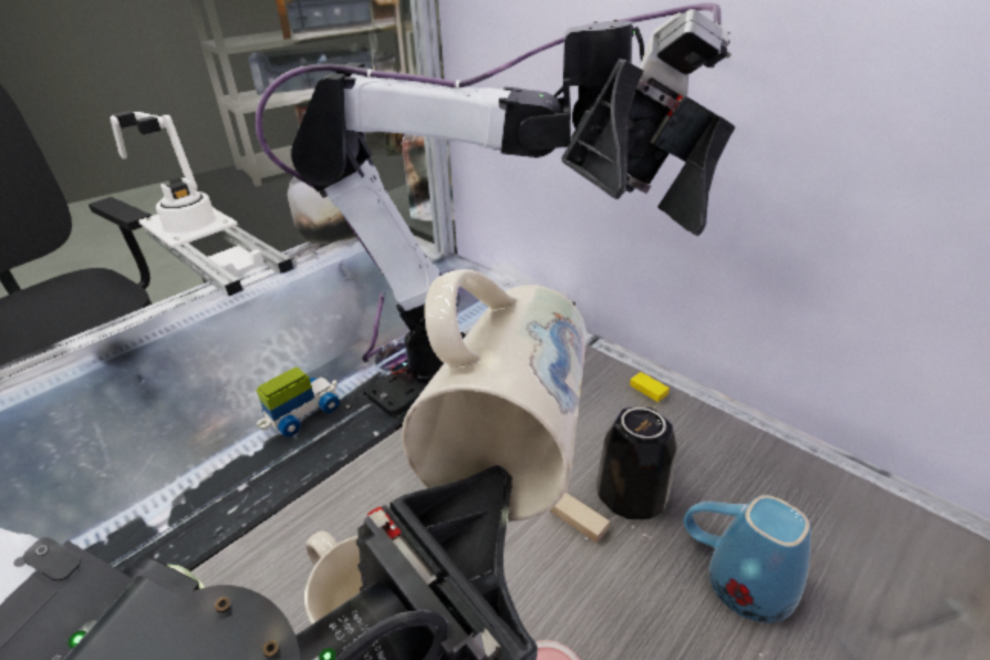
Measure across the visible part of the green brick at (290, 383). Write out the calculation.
Real size ~ 6.8 cm
Edges: (260, 400), (307, 375)
Size in pixels = sqrt((307 - 260)**2 + (400 - 375)**2) = 53 px
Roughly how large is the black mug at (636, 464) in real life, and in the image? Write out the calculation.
Real size ~ 13.0 cm
Edges: (627, 518), (646, 407)
Size in pixels = sqrt((646 - 627)**2 + (518 - 407)**2) = 113 px
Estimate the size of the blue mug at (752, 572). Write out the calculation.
Real size ~ 11.5 cm
Edges: (744, 503), (758, 621)
Size in pixels = sqrt((758 - 744)**2 + (621 - 503)**2) = 119 px
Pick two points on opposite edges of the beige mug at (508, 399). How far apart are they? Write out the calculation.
Real size ~ 8.6 cm
Edges: (427, 384), (578, 412)
Size in pixels = sqrt((578 - 427)**2 + (412 - 384)**2) = 154 px
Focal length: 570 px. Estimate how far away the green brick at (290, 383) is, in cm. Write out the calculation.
Depth = focal length * real size / size in pixels = 570 * 6.8 / 53 = 73.1 cm
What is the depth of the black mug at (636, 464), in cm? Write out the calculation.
Depth = focal length * real size / size in pixels = 570 * 13.0 / 113 = 65.6 cm
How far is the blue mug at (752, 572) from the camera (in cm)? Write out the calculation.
Depth = focal length * real size / size in pixels = 570 * 11.5 / 119 = 55.1 cm
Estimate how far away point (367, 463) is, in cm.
73.8
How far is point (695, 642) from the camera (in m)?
0.54
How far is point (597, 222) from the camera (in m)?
0.91
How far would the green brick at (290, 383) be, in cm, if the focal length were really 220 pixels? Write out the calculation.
Depth = focal length * real size / size in pixels = 220 * 6.8 / 53 = 28.2 cm
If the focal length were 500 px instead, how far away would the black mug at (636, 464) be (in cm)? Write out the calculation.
Depth = focal length * real size / size in pixels = 500 * 13.0 / 113 = 57.5 cm
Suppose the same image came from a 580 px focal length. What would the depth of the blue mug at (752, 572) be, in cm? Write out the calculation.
Depth = focal length * real size / size in pixels = 580 * 11.5 / 119 = 56.1 cm
